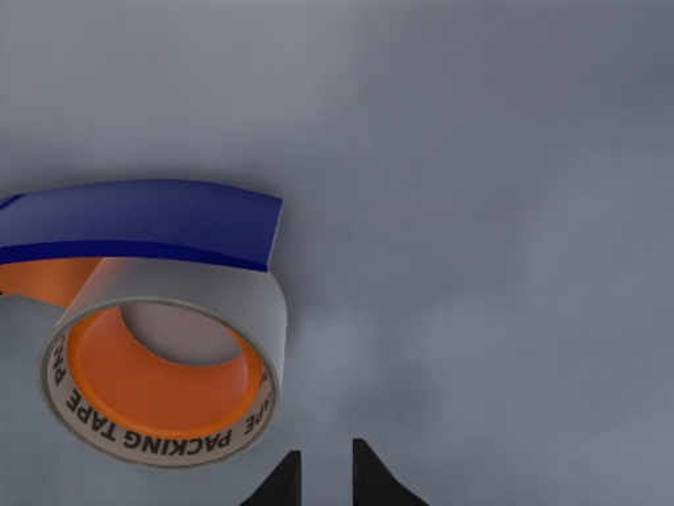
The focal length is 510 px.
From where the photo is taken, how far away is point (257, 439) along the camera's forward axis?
19.3 centimetres

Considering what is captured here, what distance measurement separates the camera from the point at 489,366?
239mm

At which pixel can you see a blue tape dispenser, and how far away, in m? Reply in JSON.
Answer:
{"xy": [208, 227], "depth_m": 0.163}

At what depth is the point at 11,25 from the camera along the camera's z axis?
172mm

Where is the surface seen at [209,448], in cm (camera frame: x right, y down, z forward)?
(-5.0, 7.7, 20.4)

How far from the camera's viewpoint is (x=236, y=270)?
18.9cm

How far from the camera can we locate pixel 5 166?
19.4cm

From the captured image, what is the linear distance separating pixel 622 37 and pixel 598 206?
0.062 metres

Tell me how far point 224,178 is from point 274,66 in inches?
1.80

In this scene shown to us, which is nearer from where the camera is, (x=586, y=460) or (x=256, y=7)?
(x=256, y=7)

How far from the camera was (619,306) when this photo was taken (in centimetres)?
22.4

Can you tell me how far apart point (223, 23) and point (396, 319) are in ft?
0.445

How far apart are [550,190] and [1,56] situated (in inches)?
8.01

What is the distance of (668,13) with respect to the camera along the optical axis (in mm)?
171

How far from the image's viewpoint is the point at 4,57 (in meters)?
0.176

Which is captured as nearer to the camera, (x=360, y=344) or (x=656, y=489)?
(x=360, y=344)

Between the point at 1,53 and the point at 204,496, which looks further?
the point at 204,496

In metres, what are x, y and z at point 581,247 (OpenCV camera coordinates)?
(0.100, -0.002, 0.210)
